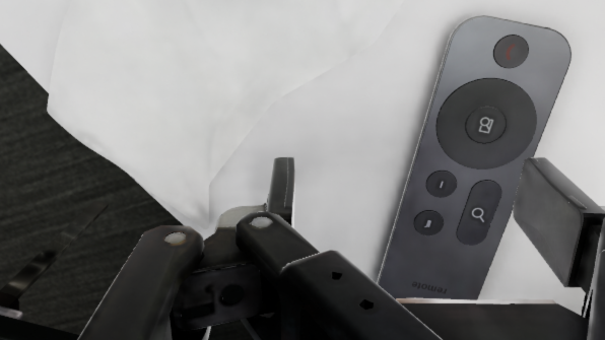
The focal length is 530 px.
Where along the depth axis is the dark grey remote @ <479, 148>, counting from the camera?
0.217 m

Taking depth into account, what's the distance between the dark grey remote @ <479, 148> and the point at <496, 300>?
0.127 m

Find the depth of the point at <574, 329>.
0.093 m

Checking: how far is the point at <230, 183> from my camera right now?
0.247 m

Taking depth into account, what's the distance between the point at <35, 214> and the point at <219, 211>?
1.134 m

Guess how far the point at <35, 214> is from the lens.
1.224 m

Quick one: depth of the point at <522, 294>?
0.254 m

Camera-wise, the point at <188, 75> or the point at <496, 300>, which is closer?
the point at <496, 300>

